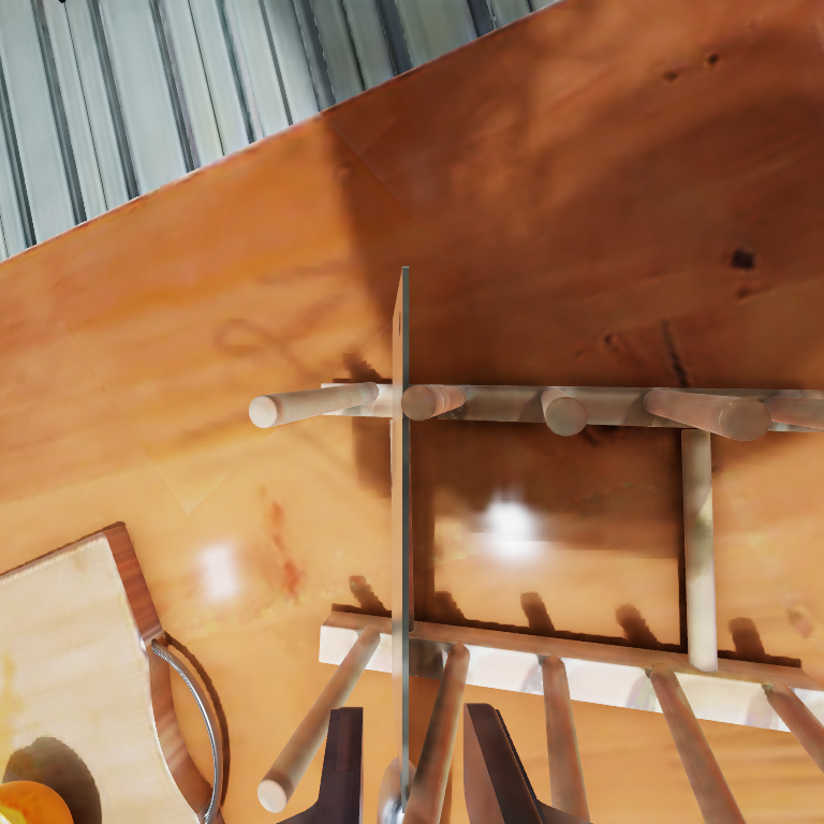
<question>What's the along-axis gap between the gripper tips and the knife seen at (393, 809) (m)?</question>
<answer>Approximately 0.040m.</answer>
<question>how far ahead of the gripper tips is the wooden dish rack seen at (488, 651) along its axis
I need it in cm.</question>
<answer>Approximately 10.7cm.</answer>
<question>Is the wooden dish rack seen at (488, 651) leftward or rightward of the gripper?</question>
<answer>Right.</answer>
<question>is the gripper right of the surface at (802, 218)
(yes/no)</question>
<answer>No.</answer>
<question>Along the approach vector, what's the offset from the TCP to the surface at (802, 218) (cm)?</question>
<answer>Approximately 9.1cm.</answer>
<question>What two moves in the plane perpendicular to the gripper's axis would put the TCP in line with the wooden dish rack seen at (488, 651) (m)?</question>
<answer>Right: 0.044m, down: 0.034m.</answer>
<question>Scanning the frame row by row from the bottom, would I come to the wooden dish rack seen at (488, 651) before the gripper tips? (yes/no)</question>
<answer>No.</answer>
